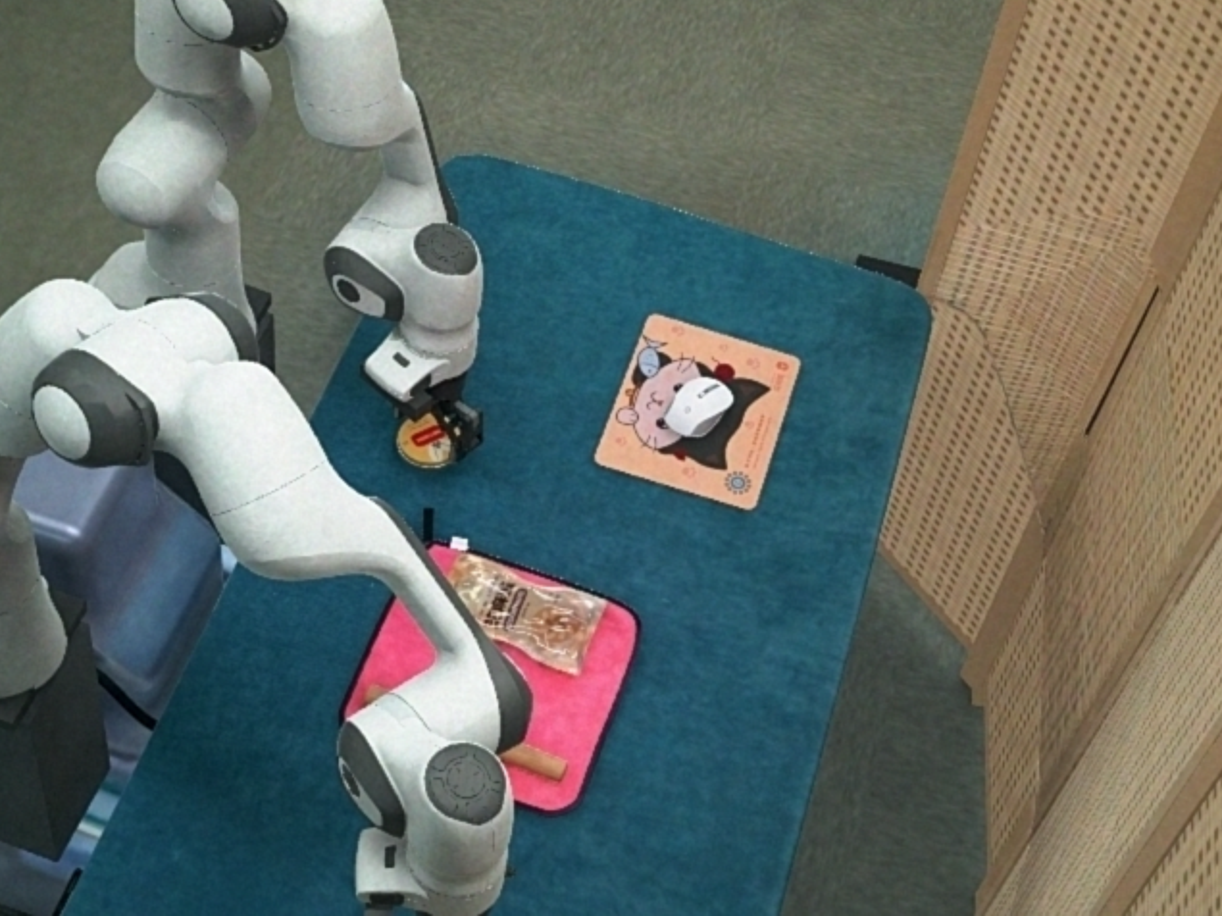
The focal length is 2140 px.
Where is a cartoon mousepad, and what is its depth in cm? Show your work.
Position in the image: (714, 458)
Endpoints: (621, 387), (777, 436)
Apparent size = √((777 - 621)² + (436 - 387)²) = 164 px
Actual size ≈ 20.2 cm
Depth = focal length × actual size / apparent size = 2140 × 20.2 / 164 = 263.6 cm
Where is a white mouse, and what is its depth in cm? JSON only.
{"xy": [691, 412], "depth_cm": 262.2}
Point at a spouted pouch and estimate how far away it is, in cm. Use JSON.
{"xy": [547, 630], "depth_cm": 241.6}
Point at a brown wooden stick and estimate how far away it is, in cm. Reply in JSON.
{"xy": [520, 757], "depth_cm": 231.5}
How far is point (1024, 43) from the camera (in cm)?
262.5
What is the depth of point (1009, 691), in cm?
311.0
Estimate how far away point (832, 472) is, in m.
2.627
